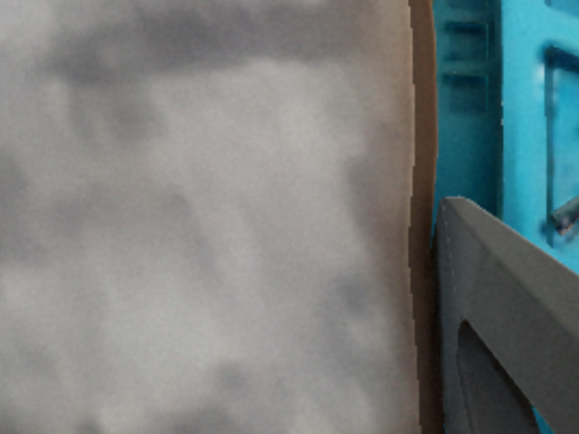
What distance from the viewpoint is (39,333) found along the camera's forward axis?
112 mm

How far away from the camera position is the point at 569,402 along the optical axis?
0.08 meters

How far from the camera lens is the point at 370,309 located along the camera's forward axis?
115 mm

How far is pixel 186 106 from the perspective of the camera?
0.11m

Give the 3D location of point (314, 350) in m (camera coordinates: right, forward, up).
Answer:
(0.003, 0.114, -0.015)

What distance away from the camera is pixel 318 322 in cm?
11.4

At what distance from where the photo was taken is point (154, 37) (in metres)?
0.11

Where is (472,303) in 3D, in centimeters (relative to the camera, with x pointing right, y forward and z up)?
(1.8, 10.6, -0.9)

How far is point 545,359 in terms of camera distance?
3.43 inches

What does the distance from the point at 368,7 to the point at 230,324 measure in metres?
0.04

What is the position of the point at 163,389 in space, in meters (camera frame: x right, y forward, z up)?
(-0.014, 0.113, -0.019)

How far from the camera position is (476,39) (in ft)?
0.51

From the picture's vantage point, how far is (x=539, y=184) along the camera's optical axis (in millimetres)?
149
